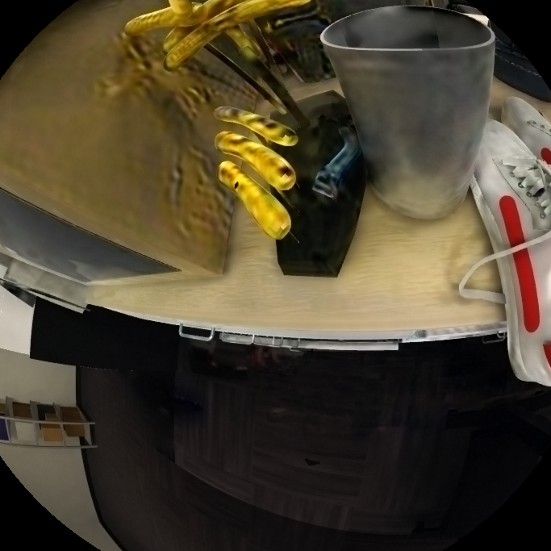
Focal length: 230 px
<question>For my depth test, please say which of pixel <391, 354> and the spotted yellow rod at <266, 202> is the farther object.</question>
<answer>pixel <391, 354></answer>
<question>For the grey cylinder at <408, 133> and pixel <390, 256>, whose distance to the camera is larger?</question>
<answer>pixel <390, 256></answer>
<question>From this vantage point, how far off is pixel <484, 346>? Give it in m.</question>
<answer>0.649 metres</answer>
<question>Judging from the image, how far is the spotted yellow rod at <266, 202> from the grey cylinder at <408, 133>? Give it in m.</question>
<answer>0.088 metres</answer>
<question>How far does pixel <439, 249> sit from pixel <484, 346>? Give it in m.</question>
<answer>0.961 metres</answer>
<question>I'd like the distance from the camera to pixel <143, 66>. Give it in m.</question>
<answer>0.134 metres</answer>
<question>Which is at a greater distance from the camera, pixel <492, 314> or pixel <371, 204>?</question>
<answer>pixel <371, 204></answer>
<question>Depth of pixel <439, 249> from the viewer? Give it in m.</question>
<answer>0.155 metres</answer>
